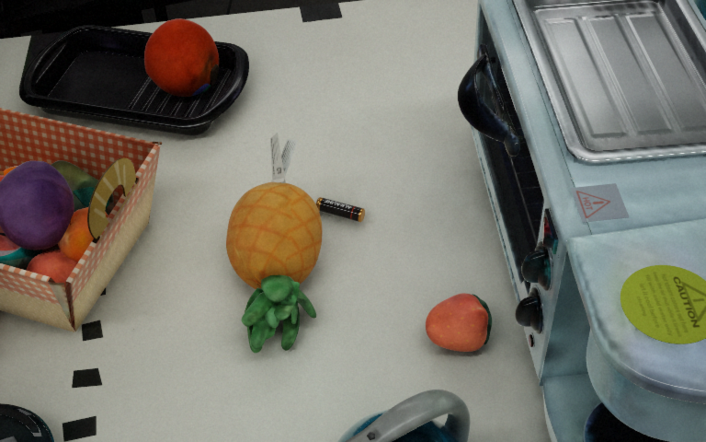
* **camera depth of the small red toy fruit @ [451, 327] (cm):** 76.7
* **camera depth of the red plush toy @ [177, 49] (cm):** 98.9
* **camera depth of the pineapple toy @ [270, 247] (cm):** 80.2
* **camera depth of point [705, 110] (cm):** 71.0
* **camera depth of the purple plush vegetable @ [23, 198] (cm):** 79.2
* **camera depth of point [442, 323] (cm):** 76.9
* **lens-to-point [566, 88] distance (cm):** 73.3
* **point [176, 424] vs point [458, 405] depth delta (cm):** 12.2
